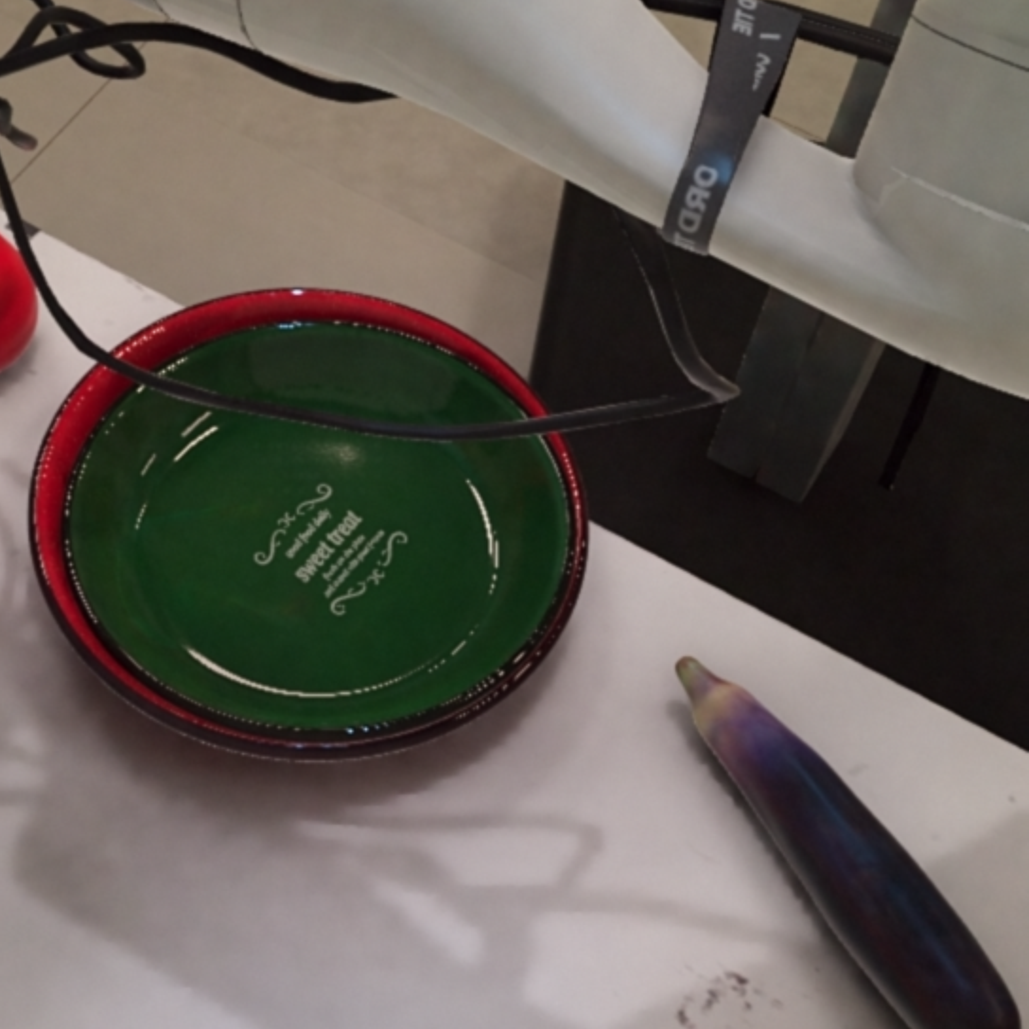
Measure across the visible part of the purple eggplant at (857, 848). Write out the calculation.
Actual size ≈ 4.1 cm
Edge pixels: (807, 888), (886, 826)
Size in the image = √((886 − 807)² + (888 − 826)²) = 100 px
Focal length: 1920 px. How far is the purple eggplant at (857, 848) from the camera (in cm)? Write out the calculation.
Distance = focal length × actual size / size in the image = 1920 × 4.1 / 100 = 78.7 cm
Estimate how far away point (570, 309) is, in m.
1.501
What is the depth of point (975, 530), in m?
1.415
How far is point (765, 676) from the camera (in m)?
0.857
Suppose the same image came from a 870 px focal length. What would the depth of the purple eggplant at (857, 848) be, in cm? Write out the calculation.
Distance = focal length × actual size / size in the image = 870 × 4.1 / 100 = 35.7 cm
